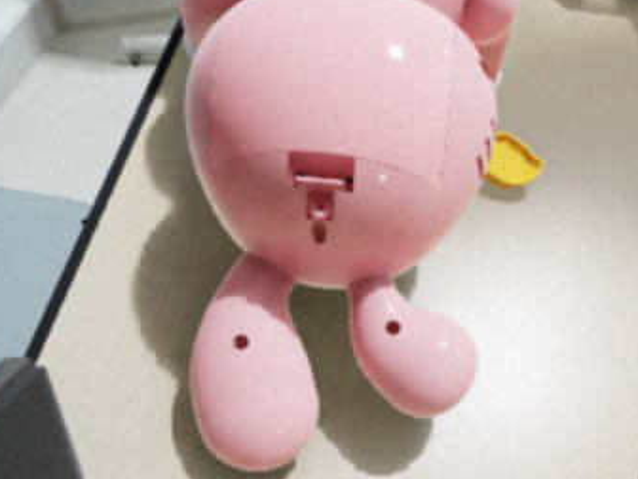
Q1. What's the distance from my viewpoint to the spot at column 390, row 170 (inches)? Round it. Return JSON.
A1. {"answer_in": 5}

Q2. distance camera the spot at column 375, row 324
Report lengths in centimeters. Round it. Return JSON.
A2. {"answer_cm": 15}

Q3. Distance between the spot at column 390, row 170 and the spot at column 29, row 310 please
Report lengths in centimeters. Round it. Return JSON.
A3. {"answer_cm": 62}

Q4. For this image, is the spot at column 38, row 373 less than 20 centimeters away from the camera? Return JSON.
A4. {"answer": true}

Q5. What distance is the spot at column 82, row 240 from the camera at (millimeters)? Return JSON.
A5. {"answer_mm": 203}

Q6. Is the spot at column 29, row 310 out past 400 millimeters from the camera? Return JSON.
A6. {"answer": true}

